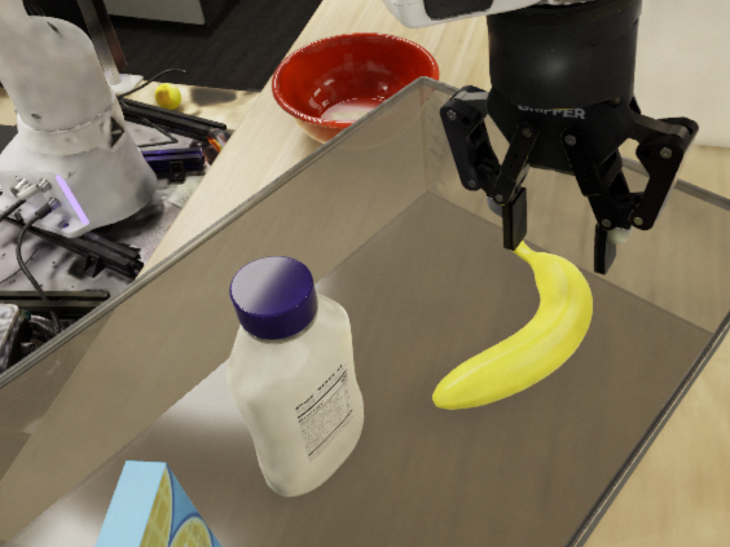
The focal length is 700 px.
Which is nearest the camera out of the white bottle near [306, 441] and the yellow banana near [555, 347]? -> white bottle
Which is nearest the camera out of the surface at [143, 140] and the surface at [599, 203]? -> surface at [599, 203]
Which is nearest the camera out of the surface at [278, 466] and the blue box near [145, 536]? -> blue box near [145, 536]
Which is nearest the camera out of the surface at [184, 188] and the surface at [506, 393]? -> surface at [506, 393]
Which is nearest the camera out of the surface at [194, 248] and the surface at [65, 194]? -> surface at [194, 248]
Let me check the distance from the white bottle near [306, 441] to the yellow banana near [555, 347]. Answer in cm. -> 18.1
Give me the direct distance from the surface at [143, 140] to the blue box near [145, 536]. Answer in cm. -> 91.3
